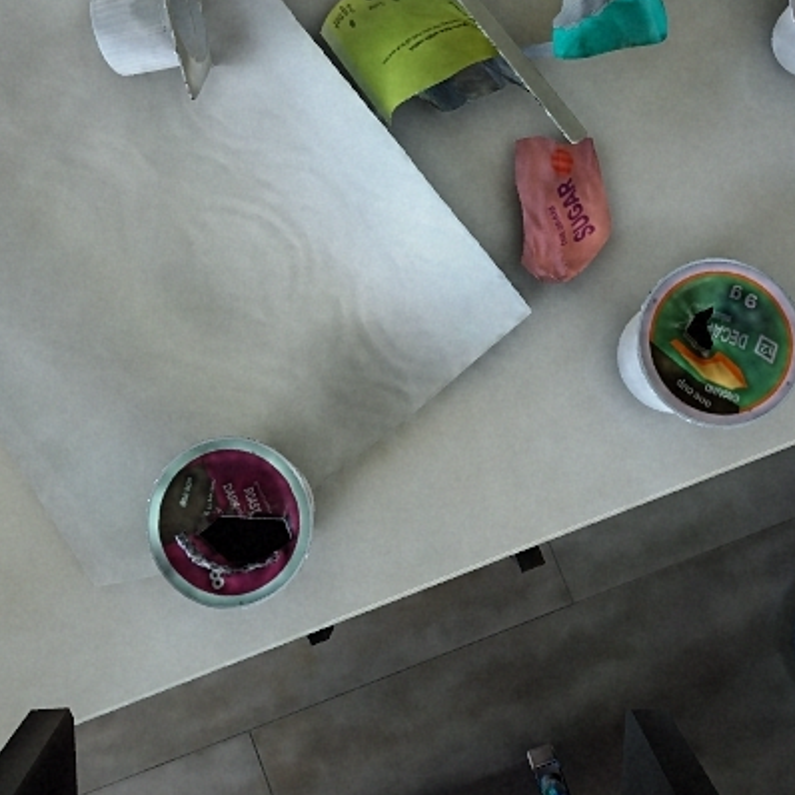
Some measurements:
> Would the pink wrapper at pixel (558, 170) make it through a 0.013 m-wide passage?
no
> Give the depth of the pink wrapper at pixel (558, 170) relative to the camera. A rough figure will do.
It's roughly 0.30 m from the lens.
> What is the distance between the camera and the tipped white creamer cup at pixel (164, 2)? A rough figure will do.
Depth: 0.27 m.
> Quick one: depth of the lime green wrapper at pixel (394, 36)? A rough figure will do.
It's about 0.30 m away.
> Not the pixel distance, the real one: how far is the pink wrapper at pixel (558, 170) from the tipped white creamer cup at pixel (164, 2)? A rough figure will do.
About 0.14 m.
